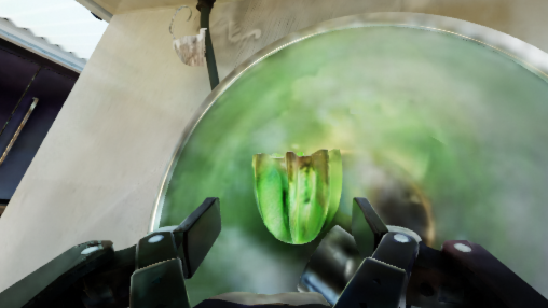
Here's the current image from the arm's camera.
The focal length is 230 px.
Q1. What's the distance to the surface at (330, 124) from the camera position, in inches?
A1. Around 6.5in.

Q2. What's the distance to the surface at (525, 178) from the camera position, in inches?
A2. Around 3.4in.

Q3. What's the distance to the surface at (82, 291) from the camera position, in inches?
A3. Around 3.7in.

Q4. What's the distance to the surface at (210, 218) from the camera position, in inches?
A4. Around 4.8in.

Q5. What's the distance to the surface at (63, 82) from the camera position, in inches?
A5. Around 52.3in.

